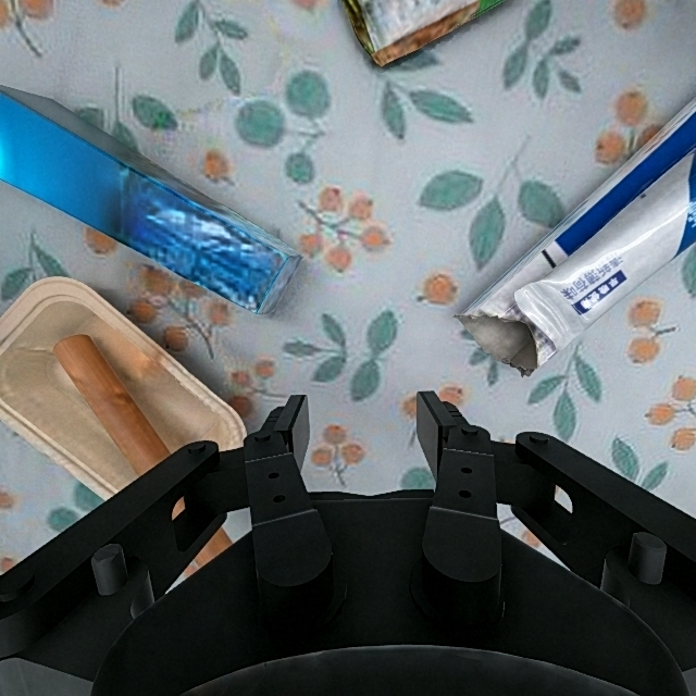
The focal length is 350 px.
front-most of the brown wooden rolling pin seen at (109, 398), the spot at pixel (198, 544) ... spot at pixel (198, 544)
the spot at pixel (548, 474) / the blue box seen at (190, 246) distance (cm) ... 22.3
range to the blue box seen at (190, 246) (cm) ... 22.4
further back: the spot at pixel (427, 499) or the spot at pixel (522, 363) ... spot at pixel (522, 363)
range the brown wooden rolling pin seen at (109, 398) to the spot at pixel (522, 363) (cm) ... 30.1
the spot at pixel (160, 234) vs the spot at pixel (656, 549) closest ... spot at pixel (656, 549)
the spot at pixel (169, 433) camera depth (cm) ... 30.2
viewer distance to the spot at pixel (548, 474) (cm) ... 9.2
